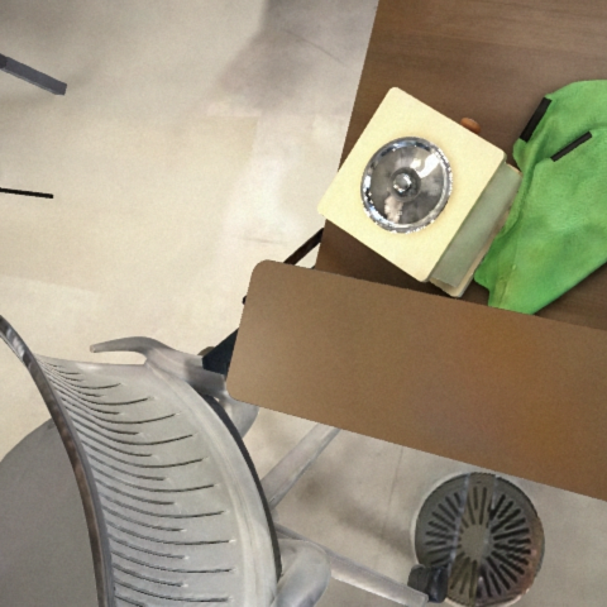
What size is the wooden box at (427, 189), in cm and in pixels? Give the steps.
Physical size ≈ 17.8 cm
Opposite edges: (355, 144), (497, 233)
Apparent size = √((497 - 355)² + (233 - 144)²) = 168 px
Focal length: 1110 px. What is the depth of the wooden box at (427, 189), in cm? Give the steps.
Depth = focal length · physical size / apparent size = 1110 · 17.8 / 168 = 117.6 cm
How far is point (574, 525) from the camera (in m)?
1.810
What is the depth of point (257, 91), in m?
2.175
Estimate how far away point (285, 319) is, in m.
1.124
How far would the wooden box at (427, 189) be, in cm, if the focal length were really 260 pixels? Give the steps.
Depth = focal length · physical size / apparent size = 260 · 17.8 / 168 = 27.5 cm
